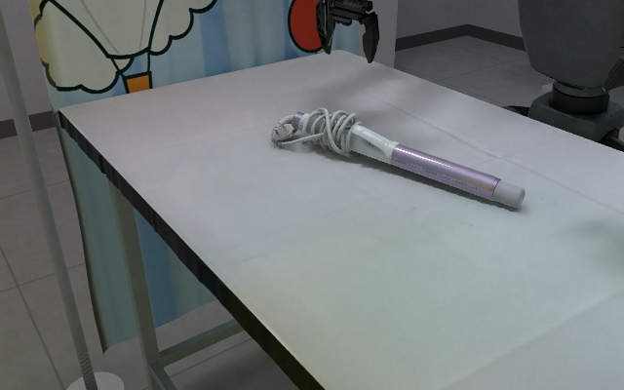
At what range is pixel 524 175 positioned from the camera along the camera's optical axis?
2.563ft

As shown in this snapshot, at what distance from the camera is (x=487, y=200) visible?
726 millimetres

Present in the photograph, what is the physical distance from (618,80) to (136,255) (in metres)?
0.87

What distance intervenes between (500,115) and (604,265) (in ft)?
1.35

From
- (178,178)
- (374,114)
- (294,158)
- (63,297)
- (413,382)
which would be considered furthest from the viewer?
(63,297)

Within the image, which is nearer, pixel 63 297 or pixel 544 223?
pixel 544 223

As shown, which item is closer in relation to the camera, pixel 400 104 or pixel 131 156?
pixel 131 156

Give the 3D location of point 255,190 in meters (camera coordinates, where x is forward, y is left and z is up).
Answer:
(0.749, 0.071, 0.006)

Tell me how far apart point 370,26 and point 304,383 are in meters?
0.55

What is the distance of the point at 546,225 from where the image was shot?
67.5 cm

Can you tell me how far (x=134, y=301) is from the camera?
1.17 m

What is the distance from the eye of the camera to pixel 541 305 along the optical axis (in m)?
0.55

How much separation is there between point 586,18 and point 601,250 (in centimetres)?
37.8

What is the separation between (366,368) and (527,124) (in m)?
0.59

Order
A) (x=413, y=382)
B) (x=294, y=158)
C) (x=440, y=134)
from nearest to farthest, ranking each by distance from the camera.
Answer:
(x=413, y=382) → (x=294, y=158) → (x=440, y=134)

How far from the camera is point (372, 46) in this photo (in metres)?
0.83

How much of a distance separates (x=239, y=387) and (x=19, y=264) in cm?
89.6

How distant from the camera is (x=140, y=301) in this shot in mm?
1175

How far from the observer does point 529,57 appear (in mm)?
977

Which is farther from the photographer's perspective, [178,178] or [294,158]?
[294,158]

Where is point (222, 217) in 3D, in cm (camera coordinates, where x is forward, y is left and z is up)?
(69.2, 10.4, -2.7)

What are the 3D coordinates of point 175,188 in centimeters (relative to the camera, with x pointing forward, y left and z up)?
(75.4, 17.4, 0.8)

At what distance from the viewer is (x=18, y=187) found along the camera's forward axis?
2303 mm
